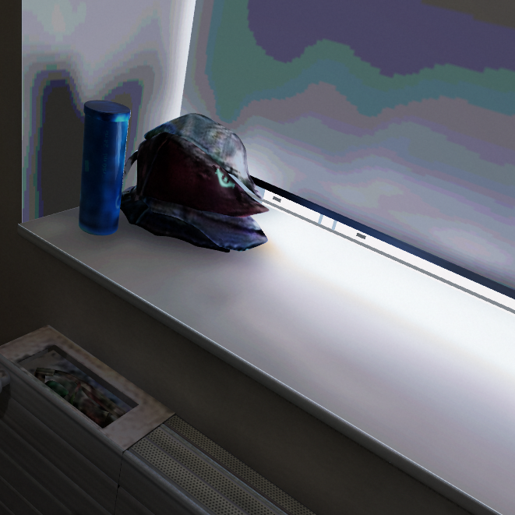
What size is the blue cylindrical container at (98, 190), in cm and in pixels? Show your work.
Actual size ≈ 22.6 cm
Opposite edges: (96, 235), (107, 101)
Size in pixels = √((107 − 96)² + (235 − 101)²) = 134 px
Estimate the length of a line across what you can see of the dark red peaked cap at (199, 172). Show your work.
Actual size ≈ 9.9 cm
Opposite edges: (191, 207), (205, 152)
Size in pixels = √((205 − 191)² + (207 − 152)²) = 57 px
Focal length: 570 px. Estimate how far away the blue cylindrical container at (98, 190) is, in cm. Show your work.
Depth = focal length × actual size / size in pixels = 570 × 22.6 / 134 = 96.1 cm
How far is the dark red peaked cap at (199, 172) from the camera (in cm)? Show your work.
Depth = focal length × actual size / size in pixels = 570 × 9.9 / 57 = 99.0 cm
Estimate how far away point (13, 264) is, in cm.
106.3
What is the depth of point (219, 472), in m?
0.82
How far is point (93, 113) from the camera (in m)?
0.90
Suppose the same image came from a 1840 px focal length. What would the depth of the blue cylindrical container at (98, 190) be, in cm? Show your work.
Depth = focal length × actual size / size in pixels = 1840 × 22.6 / 134 = 310.3 cm
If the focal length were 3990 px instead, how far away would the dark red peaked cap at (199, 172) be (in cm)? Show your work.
Depth = focal length × actual size / size in pixels = 3990 × 9.9 / 57 = 693.0 cm
